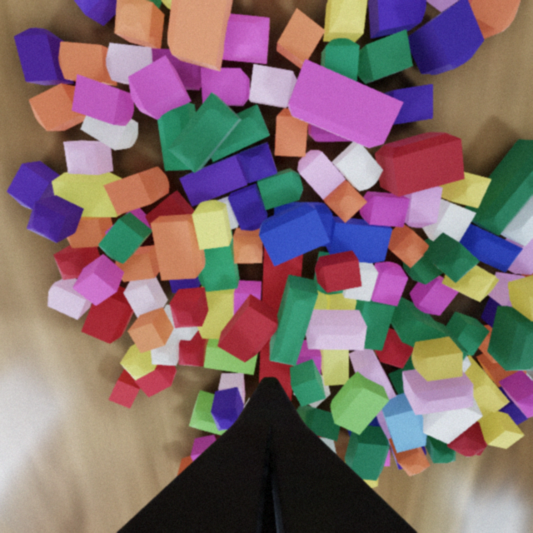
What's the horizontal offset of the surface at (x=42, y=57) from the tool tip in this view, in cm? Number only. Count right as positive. -5.5
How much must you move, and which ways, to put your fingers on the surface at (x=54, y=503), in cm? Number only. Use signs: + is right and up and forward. [-9.4, -7.4, 1.6]
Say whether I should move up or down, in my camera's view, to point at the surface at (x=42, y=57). up
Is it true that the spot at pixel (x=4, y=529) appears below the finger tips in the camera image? yes
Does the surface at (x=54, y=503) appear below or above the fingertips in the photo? below
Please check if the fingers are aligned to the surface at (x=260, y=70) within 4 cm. no
